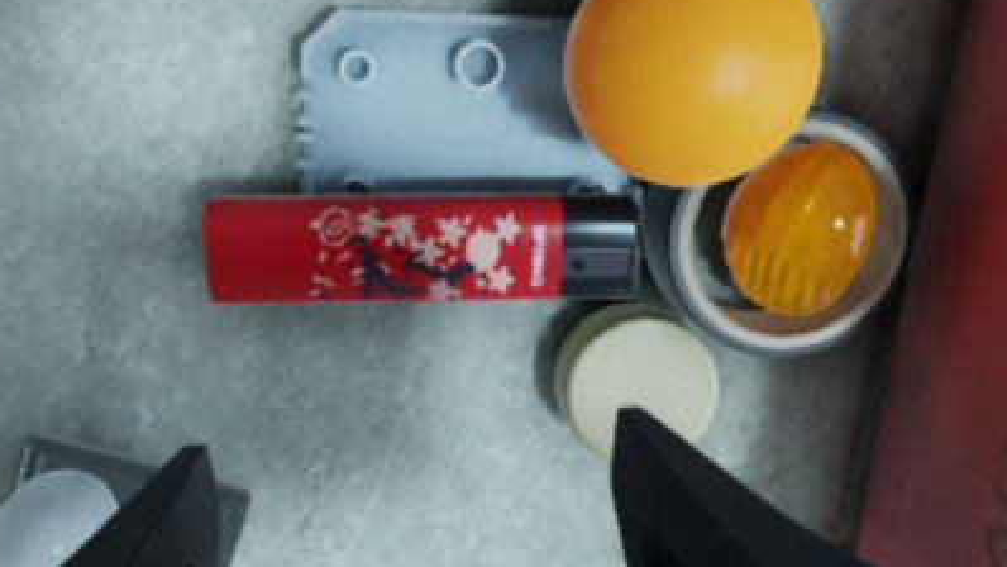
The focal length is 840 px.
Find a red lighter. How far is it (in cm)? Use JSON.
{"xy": [499, 264], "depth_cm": 15.7}
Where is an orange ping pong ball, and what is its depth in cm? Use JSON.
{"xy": [651, 36], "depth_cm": 12.4}
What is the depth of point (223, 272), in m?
0.155
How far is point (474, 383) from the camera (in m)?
0.182
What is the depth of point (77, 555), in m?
0.082
